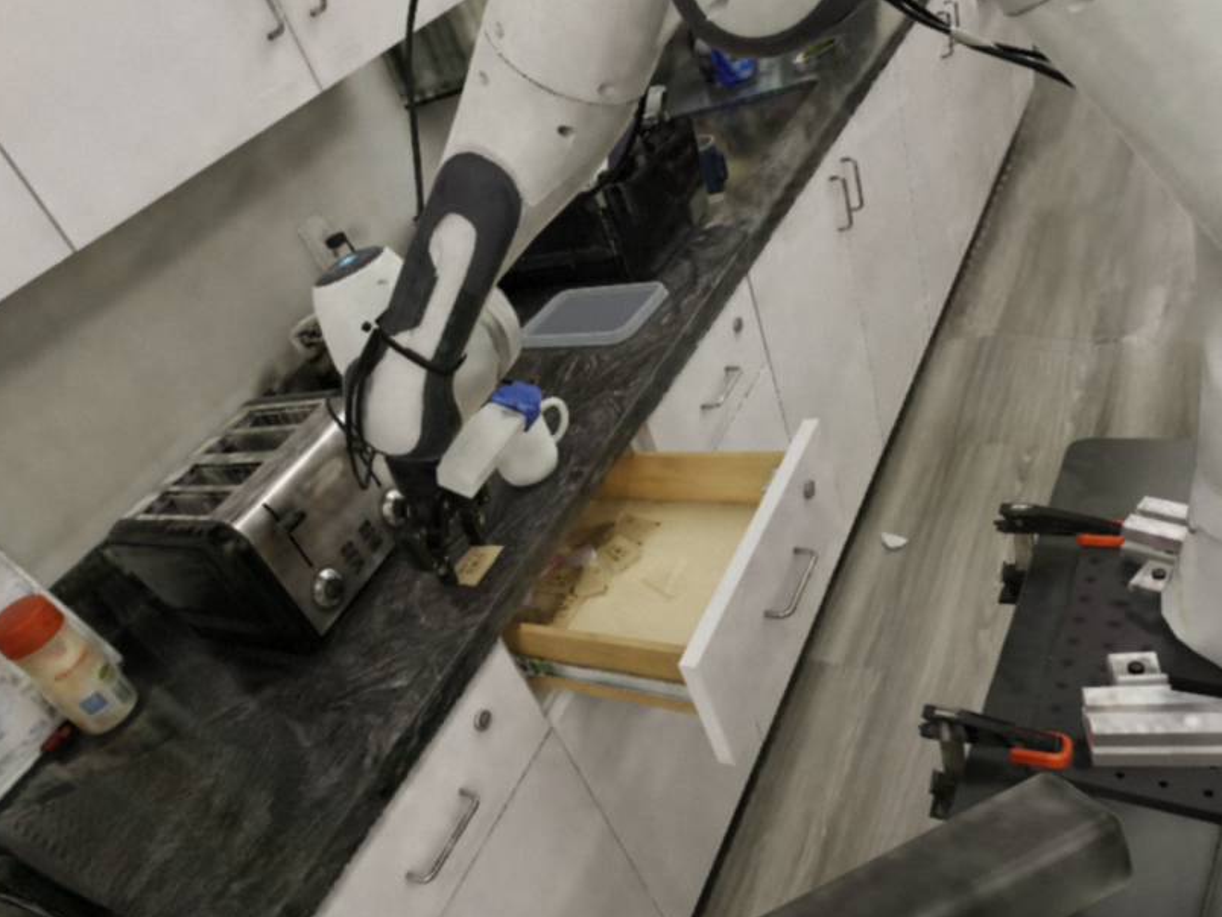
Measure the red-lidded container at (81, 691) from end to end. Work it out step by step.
Physical size ≈ 18.4 cm
Endpoints: (6, 606), (121, 722)
Size in pixels = sqrt((121 - 6)^2 + (722 - 606)^2) = 163 px
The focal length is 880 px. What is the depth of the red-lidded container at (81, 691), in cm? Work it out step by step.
Depth = focal length * physical size / size in pixels = 880 * 18.4 / 163 = 99.3 cm
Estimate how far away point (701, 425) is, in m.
1.330
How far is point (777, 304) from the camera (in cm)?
152.3
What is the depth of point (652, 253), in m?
1.401
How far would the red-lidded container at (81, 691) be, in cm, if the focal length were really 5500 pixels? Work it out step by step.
Depth = focal length * physical size / size in pixels = 5500 * 18.4 / 163 = 620.9 cm
